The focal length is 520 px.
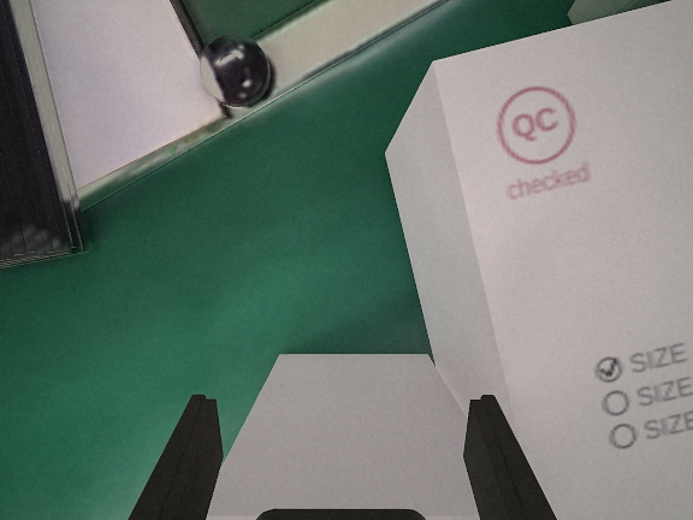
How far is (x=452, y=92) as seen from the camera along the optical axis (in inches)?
6.41

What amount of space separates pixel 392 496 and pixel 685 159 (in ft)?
0.490

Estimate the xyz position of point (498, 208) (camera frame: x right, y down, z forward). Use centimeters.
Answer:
(4.9, -1.6, 16.6)

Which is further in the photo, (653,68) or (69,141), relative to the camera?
(69,141)

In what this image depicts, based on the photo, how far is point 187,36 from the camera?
36.8 centimetres

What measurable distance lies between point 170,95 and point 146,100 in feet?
0.058

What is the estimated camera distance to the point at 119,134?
1.224 ft

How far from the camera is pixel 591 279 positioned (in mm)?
167

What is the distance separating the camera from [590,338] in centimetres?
16.8

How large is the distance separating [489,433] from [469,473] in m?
0.021

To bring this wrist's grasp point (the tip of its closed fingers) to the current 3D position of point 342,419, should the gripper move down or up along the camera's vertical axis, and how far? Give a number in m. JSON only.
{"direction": "down", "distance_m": 0.030}

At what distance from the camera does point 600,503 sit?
0.172 meters

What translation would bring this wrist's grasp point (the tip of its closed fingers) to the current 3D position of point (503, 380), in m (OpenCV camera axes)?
(0.053, -0.009, 0.020)

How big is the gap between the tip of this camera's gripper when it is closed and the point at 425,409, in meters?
0.130

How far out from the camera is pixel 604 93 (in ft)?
0.534

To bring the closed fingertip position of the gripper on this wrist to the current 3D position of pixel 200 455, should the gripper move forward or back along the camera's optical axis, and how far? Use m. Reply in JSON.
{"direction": "back", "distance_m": 0.021}

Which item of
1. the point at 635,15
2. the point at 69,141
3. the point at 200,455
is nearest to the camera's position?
the point at 200,455

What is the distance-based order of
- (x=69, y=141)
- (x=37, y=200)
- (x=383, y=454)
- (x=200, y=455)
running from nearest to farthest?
(x=200, y=455)
(x=383, y=454)
(x=37, y=200)
(x=69, y=141)

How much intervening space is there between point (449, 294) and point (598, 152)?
0.096 metres

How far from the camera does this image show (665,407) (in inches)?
6.69

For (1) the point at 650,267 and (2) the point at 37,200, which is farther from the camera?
(2) the point at 37,200

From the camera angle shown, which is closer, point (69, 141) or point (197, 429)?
point (197, 429)

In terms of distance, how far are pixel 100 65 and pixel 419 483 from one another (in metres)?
0.349

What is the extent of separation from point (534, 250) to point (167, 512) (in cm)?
12.7

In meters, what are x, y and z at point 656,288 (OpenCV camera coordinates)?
(0.100, 0.009, 0.167)

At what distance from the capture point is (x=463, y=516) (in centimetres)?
17.3

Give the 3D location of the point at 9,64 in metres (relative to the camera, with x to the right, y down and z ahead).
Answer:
(-0.213, -0.124, 0.326)
